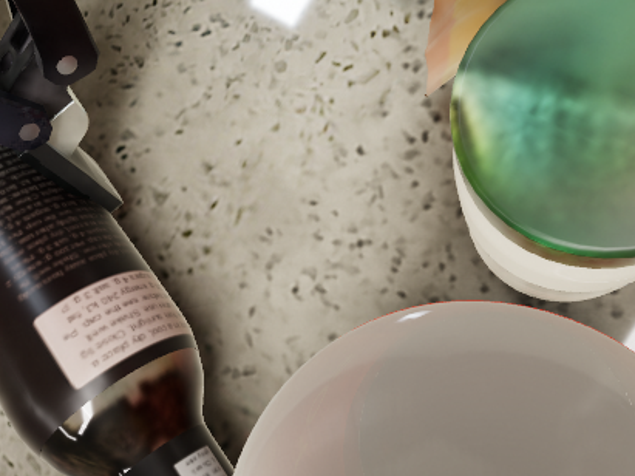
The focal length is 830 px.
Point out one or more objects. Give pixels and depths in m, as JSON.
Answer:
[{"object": "small dark sauce bottle", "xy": [136, 421], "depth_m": 0.192}]

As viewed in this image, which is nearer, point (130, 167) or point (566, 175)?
point (566, 175)

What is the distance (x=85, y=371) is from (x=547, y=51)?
4.86 inches

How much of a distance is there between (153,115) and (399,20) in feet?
0.264

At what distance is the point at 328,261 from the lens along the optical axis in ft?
0.795

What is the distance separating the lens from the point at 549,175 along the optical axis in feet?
0.393

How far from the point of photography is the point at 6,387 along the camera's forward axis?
0.195 metres

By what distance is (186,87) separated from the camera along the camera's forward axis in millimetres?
258

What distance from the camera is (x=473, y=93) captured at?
123 mm

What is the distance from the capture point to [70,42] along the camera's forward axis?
17.9 centimetres

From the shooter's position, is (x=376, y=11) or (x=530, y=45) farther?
(x=376, y=11)

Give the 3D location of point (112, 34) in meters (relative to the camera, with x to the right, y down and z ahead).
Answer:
(-0.067, -0.067, 0.266)

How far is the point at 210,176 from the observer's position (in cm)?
25.3

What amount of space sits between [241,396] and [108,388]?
0.062m

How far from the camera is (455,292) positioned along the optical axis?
0.766ft

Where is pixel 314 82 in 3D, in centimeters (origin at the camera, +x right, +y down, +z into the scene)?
(-0.1, -4.6, 24.9)
